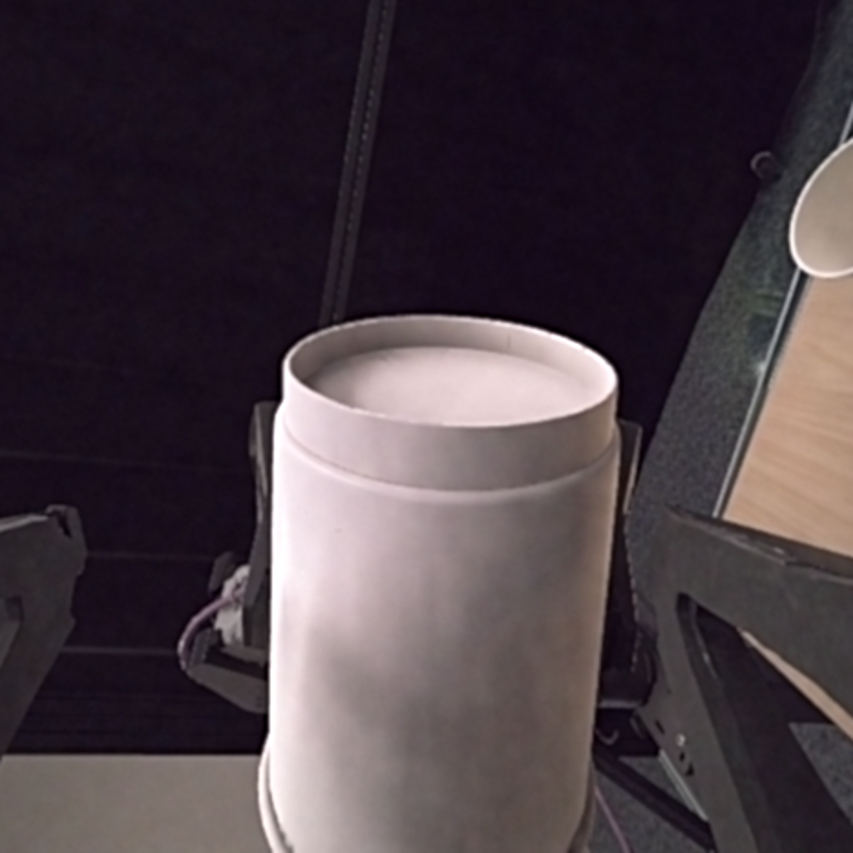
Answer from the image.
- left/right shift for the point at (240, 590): left 14 cm
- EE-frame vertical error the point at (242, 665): down 28 cm
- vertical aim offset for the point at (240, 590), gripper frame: down 22 cm
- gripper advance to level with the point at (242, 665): 23 cm
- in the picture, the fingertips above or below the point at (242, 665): above
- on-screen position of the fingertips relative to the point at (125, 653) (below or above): above
